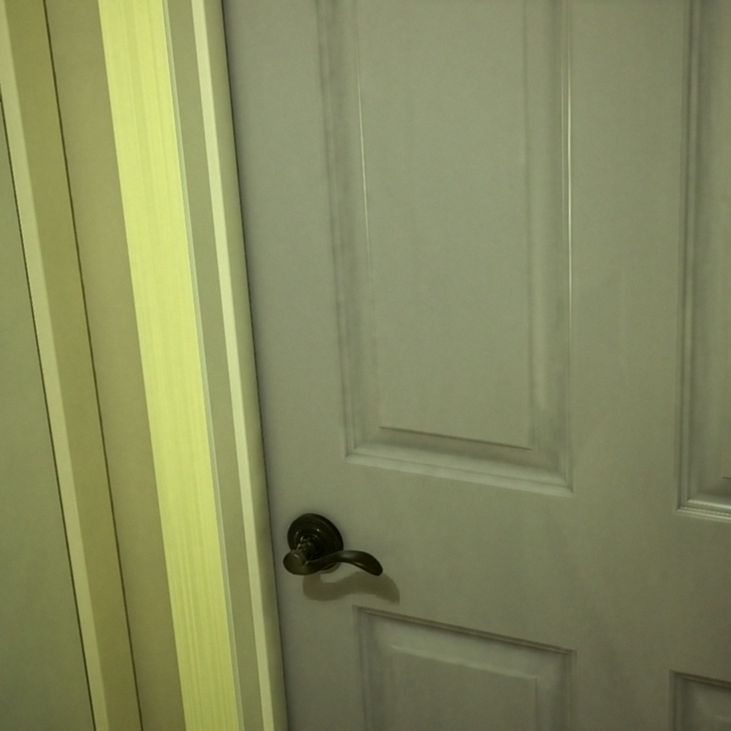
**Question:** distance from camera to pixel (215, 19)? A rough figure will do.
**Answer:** Pixel (215, 19) sits about 1.4m away.

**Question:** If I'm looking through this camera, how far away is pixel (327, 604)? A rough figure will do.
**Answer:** Around 1.6m.

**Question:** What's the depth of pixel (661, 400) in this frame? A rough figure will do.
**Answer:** Somewhere near 1.3m.

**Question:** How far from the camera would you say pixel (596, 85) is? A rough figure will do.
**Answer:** 1.3m or so.

